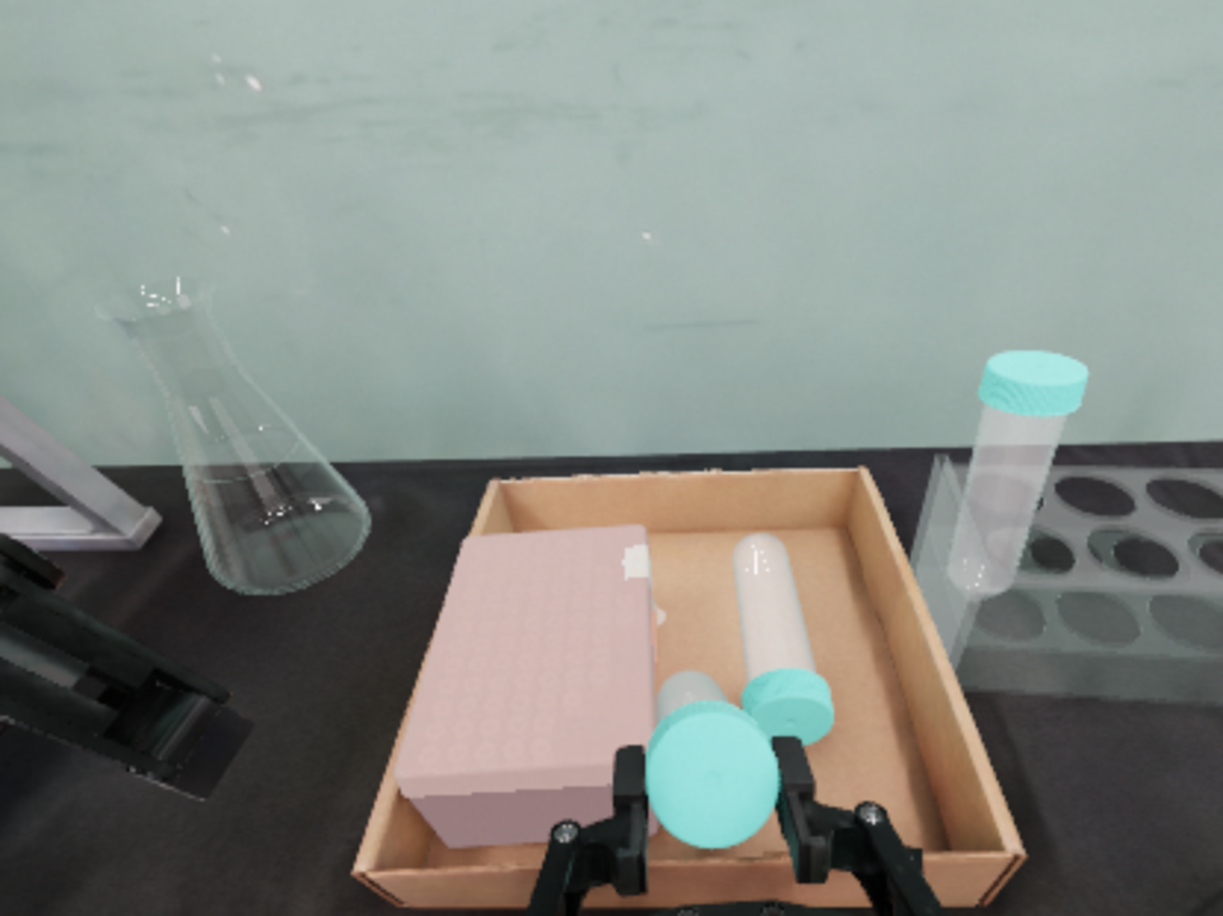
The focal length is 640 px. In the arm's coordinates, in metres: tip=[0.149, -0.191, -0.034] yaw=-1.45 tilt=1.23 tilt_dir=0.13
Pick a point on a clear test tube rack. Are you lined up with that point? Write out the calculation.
Clear test tube rack: pixel (1177, 646)
Where the gripper would land if it went straight down: (709, 803)
Error right in the picture ~ 0.184 m
Error up in the picture ~ 0.063 m
Picture right, in the arm's axes = (cos(yaw), sin(yaw)) = (cos(-1.45), sin(-1.45)) = (0.121, -0.993)
Picture up, in the arm's axes = (-sin(yaw), cos(yaw)) = (0.993, 0.121)
Move = error right * picture right + error up * picture up = 0.184 * (0.121, -0.993) + 0.063 * (0.993, 0.121) = (0.085, -0.175) m
New position = tip + move = (0.149, -0.191) + (0.085, -0.175) = (0.234, -0.366) m
Length of the move = sqrt(0.085**2 + (-0.175)**2) = 0.195 m
Lined up (within 0.02 m)? 0.195 >= 0.02, so no
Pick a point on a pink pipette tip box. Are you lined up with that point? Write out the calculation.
Pink pipette tip box: pixel (517, 634)
Where the gripper would land if it went straight down: (709, 803)
Error right in the picture ~ -0.066 m
Error up in the picture ~ 0.070 m
Picture right, in the arm's axes = (cos(yaw), sin(yaw)) = (cos(-1.45), sin(-1.45)) = (0.121, -0.993)
Picture up, in the arm's axes = (-sin(yaw), cos(yaw)) = (0.993, 0.121)
Move = error right * picture right + error up * picture up = -0.066 * (0.121, -0.993) + 0.070 * (0.993, 0.121) = (0.062, 0.074) m
New position = tip + move = (0.149, -0.191) + (0.062, 0.074) = (0.211, -0.117) m
Length of the move = sqrt(0.062**2 + 0.074**2) = 0.097 m
Lined up (within 0.02 m)? 0.097 >= 0.02, so no
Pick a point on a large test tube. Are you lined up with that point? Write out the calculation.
Large test tube: pixel (1024, 452)
Where the gripper would land if it went straight down: (709, 803)
Error right in the picture ~ 0.131 m
Error up in the picture ~ 0.113 m
Picture right, in the arm's axes = (cos(yaw), sin(yaw)) = (cos(-1.45), sin(-1.45)) = (0.121, -0.993)
Picture up, in the arm's axes = (-sin(yaw), cos(yaw)) = (0.993, 0.121)
Move = error right * picture right + error up * picture up = 0.131 * (0.121, -0.993) + 0.113 * (0.993, 0.121) = (0.128, -0.116) m
New position = tip + move = (0.149, -0.191) + (0.128, -0.116) = (0.277, -0.307) m
Length of the move = sqrt(0.128**2 + (-0.116)**2) = 0.173 m
Lined up (within 0.02 m)? 0.173 >= 0.02, so no
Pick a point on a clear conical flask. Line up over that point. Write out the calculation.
Clear conical flask: pixel (281, 519)
Where the gripper would land if it went straight down: (709, 803)
Error right in the picture ~ -0.202 m
Error up in the picture ~ 0.169 m
Picture right, in the arm's axes = (cos(yaw), sin(yaw)) = (cos(-1.45), sin(-1.45)) = (0.121, -0.993)
Picture up, in the arm's axes = (-sin(yaw), cos(yaw)) = (0.993, 0.121)
Move = error right * picture right + error up * picture up = -0.202 * (0.121, -0.993) + 0.169 * (0.993, 0.121) = (0.143, 0.221) m
New position = tip + move = (0.149, -0.191) + (0.143, 0.221) = (0.292, 0.030) m
Length of the move = sqrt(0.143**2 + 0.221**2) = 0.263 m
Lined up already (within 0.02 m)? 0.263 >= 0.02, so no
